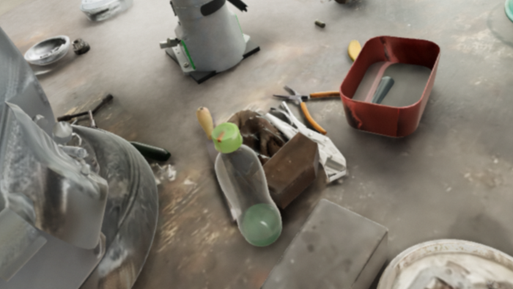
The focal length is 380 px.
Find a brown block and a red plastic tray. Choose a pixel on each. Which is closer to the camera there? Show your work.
Brown block: at (281, 167), depth ≈ 54.9 cm
Red plastic tray: at (410, 55), depth ≈ 67.7 cm
Comparison: 54.9 < 67.7
Closer to the camera: brown block
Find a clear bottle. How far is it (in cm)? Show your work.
Location: (250, 212)
Opposite edges: (230, 203), (268, 188)
Size in the image = √((268 − 230)² + (203 − 188)²) = 41 px
Actual size ≈ 4.9 cm
Depth = focal length × actual size ÷ size in the image = 380 × 4.9 ÷ 41 = 45.4 cm
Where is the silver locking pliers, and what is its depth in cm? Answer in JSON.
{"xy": [327, 156], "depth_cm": 59.1}
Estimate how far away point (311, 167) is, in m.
0.544
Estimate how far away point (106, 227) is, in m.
0.483
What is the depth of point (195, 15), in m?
0.784
